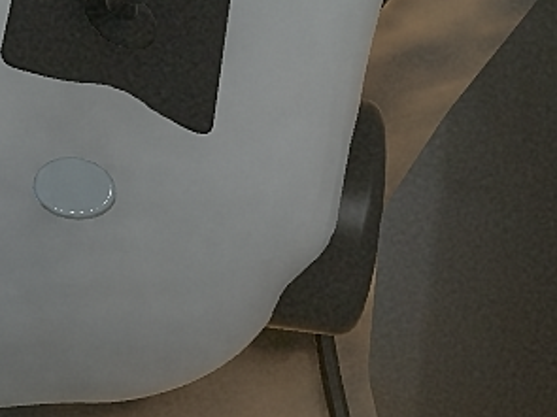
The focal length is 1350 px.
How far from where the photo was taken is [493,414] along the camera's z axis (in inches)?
2.14

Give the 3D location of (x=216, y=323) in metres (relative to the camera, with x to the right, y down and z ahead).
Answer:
(-0.007, 0.012, 0.144)

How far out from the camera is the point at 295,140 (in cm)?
14.3

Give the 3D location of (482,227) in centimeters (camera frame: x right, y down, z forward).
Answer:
(0.8, 0.1, 5.5)

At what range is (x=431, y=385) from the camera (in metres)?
0.06

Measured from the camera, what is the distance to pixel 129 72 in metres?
0.14

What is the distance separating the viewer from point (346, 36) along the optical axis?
0.15 meters

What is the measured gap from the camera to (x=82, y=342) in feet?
0.45

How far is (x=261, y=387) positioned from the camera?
17.4 cm

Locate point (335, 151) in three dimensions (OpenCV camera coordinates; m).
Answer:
(0.006, -0.006, 0.147)

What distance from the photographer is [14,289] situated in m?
0.13

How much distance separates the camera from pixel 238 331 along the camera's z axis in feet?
0.48
